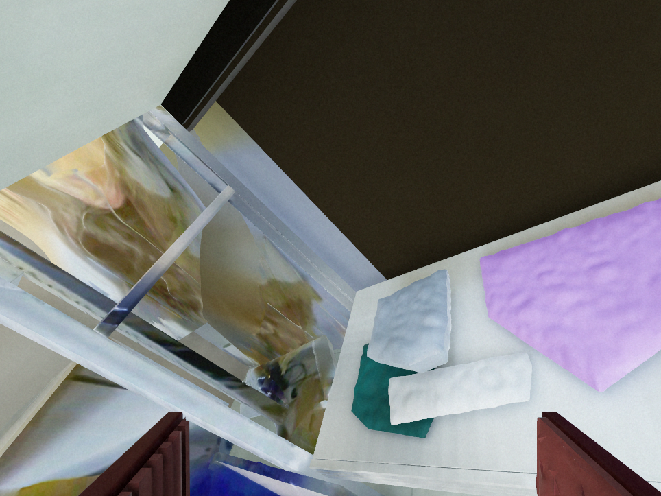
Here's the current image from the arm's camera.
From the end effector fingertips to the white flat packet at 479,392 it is 392 mm.
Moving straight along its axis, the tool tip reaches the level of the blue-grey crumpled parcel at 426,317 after 399 mm.
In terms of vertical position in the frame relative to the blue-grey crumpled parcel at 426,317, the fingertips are further down.
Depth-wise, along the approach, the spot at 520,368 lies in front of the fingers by 315 mm.
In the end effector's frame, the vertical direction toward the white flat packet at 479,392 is down.
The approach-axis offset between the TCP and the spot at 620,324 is 269 mm.
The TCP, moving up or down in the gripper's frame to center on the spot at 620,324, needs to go 44 mm down.
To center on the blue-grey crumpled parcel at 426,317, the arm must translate right.
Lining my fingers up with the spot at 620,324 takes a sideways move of 311 mm to the right.
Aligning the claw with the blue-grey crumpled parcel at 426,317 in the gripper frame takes 125 mm to the right and 72 mm down.
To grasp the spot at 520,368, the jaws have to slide right.
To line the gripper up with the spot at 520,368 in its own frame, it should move 223 mm to the right and 115 mm down.
